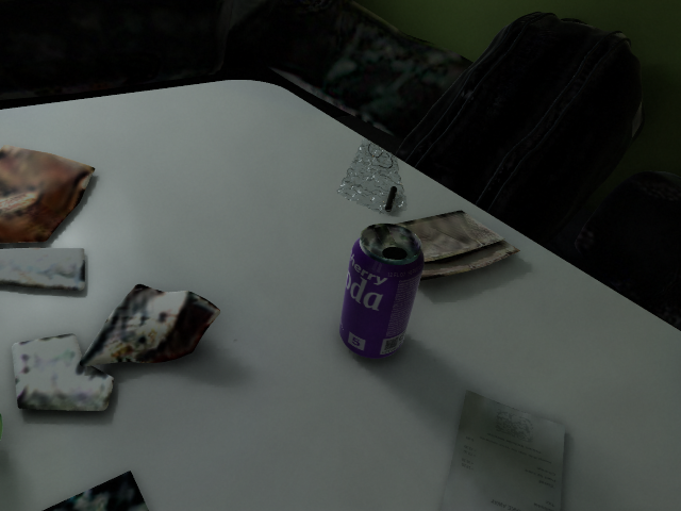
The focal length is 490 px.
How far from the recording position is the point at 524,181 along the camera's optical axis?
835mm

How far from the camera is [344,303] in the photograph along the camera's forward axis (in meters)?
0.462

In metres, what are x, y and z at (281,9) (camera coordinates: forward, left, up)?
(1.621, 0.195, 0.813)

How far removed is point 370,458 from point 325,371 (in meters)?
0.093

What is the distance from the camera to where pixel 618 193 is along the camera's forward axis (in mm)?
980

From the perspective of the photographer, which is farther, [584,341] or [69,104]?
[69,104]

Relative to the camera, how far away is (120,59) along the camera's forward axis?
1.380 m

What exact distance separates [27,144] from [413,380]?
67.0cm

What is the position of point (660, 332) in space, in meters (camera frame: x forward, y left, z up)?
(0.551, -0.359, -0.087)

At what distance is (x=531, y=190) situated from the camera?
0.829 meters

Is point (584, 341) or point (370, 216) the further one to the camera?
point (370, 216)

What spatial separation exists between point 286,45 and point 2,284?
1351mm

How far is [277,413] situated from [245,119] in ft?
2.035

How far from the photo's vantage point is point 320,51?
1.515 m

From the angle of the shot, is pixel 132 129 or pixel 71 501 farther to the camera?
pixel 132 129

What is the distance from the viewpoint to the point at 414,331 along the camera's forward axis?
51.2cm

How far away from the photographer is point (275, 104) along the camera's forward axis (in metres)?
0.964
